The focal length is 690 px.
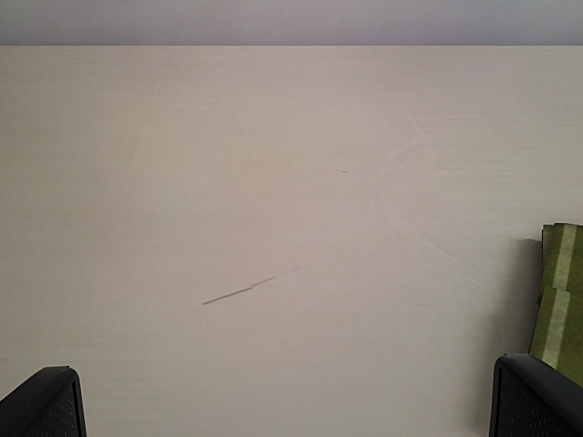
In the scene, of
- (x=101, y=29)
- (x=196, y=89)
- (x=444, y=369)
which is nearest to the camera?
(x=444, y=369)

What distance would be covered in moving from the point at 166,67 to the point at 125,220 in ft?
0.765

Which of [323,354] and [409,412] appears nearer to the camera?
[409,412]

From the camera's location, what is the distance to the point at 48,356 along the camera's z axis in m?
0.342

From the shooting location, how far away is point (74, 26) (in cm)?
64.5

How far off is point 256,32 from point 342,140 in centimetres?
19.5

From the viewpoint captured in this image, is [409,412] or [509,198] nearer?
[409,412]

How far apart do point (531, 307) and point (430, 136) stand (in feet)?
0.618

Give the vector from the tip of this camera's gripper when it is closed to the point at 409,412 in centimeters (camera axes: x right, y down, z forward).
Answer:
(5.6, 5.8, 20.1)

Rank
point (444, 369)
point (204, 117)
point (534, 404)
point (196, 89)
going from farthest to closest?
point (196, 89) → point (204, 117) → point (444, 369) → point (534, 404)

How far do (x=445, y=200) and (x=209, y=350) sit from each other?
20.2cm

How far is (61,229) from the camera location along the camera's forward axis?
16.74 inches

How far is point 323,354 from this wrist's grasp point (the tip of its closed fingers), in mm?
231

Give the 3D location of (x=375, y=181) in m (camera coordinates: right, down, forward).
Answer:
(0.058, -0.026, 0.481)

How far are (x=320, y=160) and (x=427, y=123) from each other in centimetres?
10.6

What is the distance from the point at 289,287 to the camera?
39.0cm

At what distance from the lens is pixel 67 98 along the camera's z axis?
567 mm

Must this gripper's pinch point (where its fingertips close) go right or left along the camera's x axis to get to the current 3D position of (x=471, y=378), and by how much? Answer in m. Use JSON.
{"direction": "right", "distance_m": 0.090}

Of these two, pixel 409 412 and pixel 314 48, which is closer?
pixel 409 412

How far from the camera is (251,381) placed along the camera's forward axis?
33.5cm

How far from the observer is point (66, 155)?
19.51 inches

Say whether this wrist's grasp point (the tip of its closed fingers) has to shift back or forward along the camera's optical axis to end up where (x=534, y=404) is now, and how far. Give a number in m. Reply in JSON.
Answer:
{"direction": "back", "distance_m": 0.018}

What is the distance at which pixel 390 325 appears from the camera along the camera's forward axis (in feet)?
1.212

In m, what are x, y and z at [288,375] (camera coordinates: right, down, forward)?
(-0.002, 0.078, 0.339)

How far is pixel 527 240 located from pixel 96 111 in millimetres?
342

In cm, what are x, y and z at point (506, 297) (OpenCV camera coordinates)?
(12.1, 4.5, 39.1)

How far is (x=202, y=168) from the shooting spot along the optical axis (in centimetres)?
48.7
